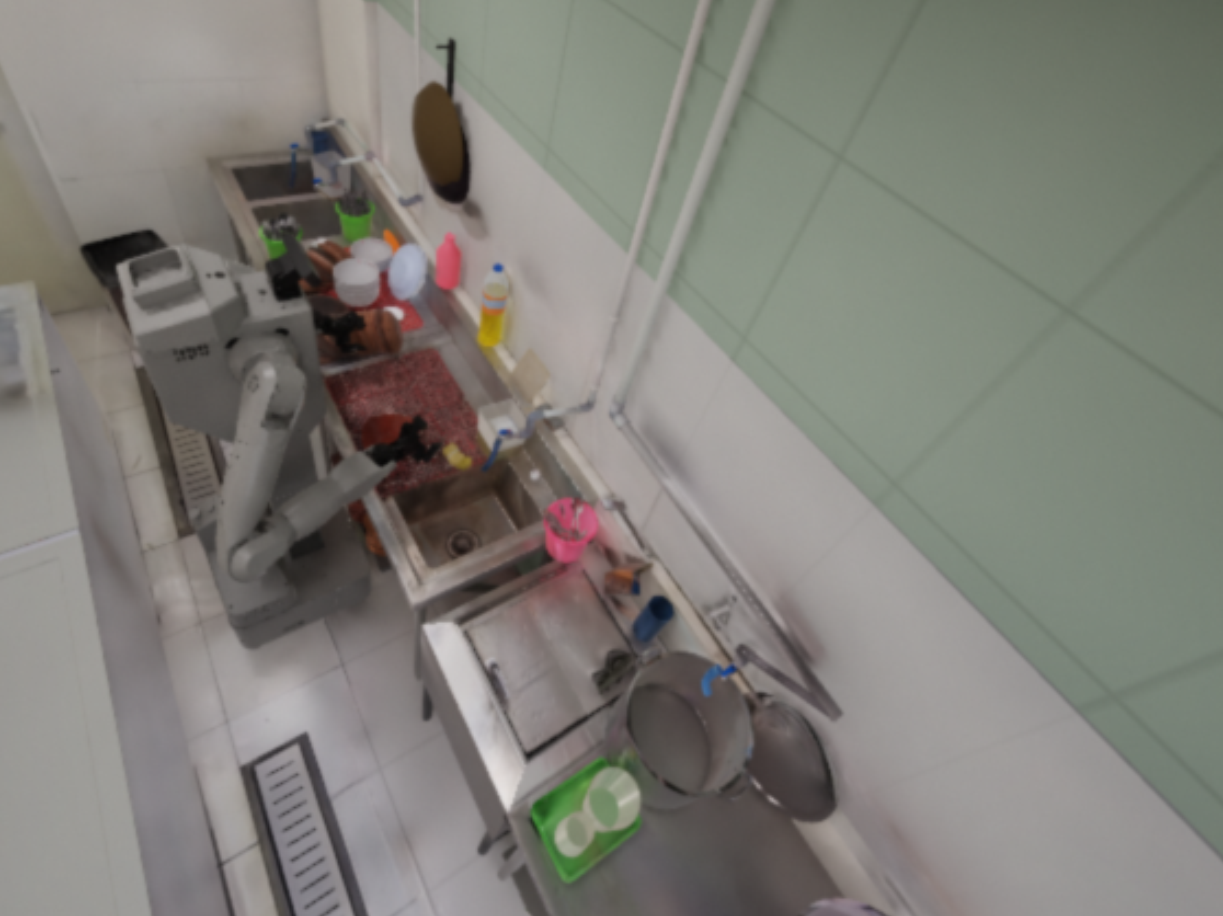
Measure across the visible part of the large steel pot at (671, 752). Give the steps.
Real size ≈ 34.7 cm
Opposite edges: (607, 726), (751, 726)
Size in the image = 751 − 607 = 144 px
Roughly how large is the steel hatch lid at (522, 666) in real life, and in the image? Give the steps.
Real size ≈ 35.1 cm
Opposite edges: (495, 613), (556, 734)
Size in the image = √((556 − 495)² + (734 − 613)²) = 136 px
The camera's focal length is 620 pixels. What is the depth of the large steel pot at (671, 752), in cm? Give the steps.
Depth = focal length × real size ÷ size in the image = 620 × 34.7 ÷ 144 = 149.4 cm
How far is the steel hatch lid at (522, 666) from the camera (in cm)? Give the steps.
Depth = focal length × real size ÷ size in the image = 620 × 35.1 ÷ 136 = 160.0 cm
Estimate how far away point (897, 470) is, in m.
1.09
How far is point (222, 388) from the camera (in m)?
1.60
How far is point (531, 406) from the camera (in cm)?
213.7
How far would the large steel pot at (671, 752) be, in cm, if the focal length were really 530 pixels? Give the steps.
Depth = focal length × real size ÷ size in the image = 530 × 34.7 ÷ 144 = 127.7 cm
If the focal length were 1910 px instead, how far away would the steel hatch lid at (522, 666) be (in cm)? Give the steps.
Depth = focal length × real size ÷ size in the image = 1910 × 35.1 ÷ 136 = 492.9 cm
